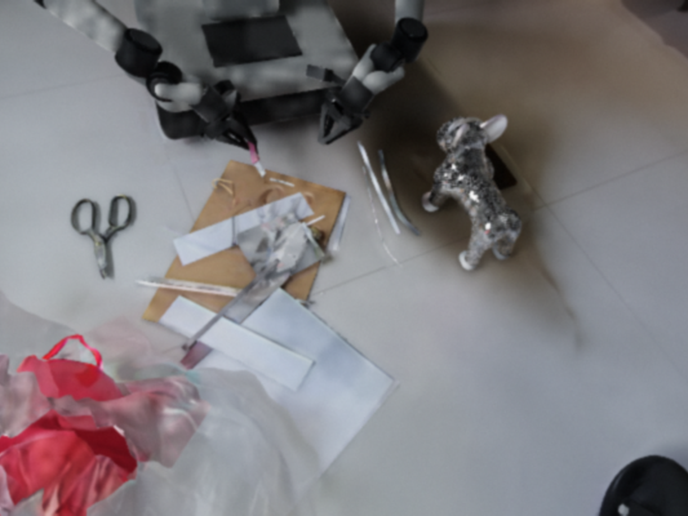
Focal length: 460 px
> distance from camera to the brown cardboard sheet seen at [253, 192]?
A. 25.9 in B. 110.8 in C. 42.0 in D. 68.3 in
C
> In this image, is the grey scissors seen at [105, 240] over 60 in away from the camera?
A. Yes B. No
B
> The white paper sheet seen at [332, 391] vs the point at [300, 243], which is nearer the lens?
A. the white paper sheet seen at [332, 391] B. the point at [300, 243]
A
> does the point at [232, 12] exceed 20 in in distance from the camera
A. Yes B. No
A
